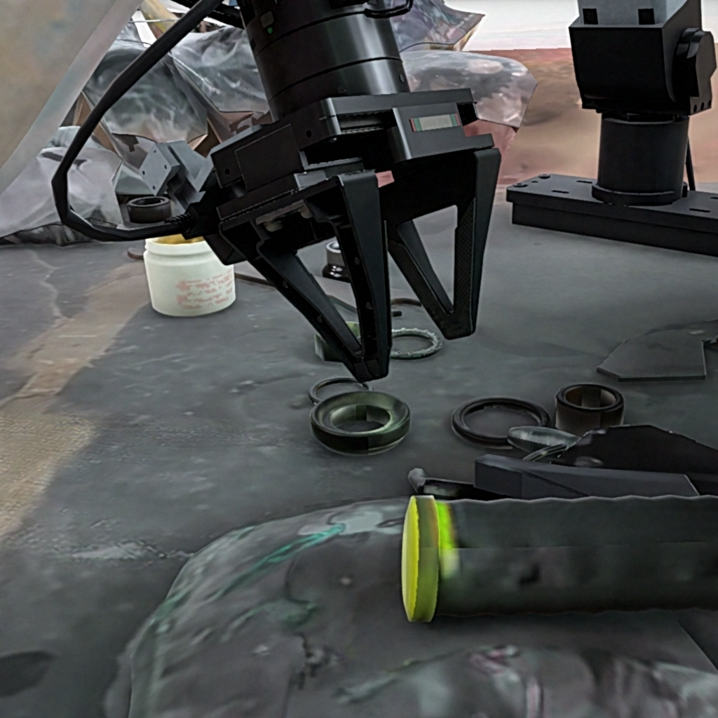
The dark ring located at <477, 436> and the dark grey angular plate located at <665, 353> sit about 13.7 cm from each other.
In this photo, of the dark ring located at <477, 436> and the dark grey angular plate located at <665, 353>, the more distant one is the dark grey angular plate.
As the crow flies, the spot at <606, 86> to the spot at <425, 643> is 49.5 cm.
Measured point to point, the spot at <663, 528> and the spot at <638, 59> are 45.1 cm apart.
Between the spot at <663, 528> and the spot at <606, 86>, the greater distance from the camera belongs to the spot at <606, 86>.
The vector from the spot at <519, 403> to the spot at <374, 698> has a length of 22.1 cm.
